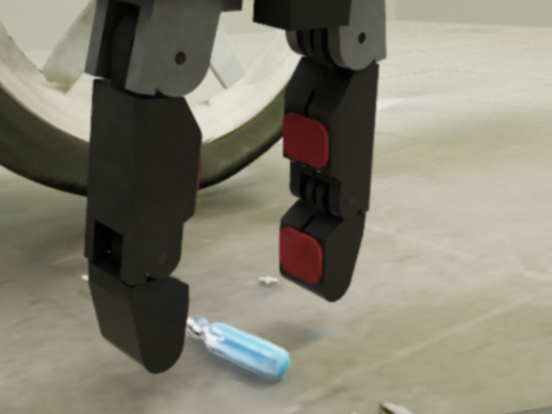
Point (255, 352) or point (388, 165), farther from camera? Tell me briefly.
Point (388, 165) lies farther out.

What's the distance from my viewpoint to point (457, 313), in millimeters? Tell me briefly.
Roughly 551 mm from the viewpoint.

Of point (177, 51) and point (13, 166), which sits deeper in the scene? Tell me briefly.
Point (13, 166), I'd say.

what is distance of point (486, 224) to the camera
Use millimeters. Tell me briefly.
Point (486, 224) sits about 733 mm away.

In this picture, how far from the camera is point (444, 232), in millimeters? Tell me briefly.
About 714 mm from the camera.

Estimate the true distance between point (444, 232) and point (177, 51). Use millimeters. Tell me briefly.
approx 400 mm

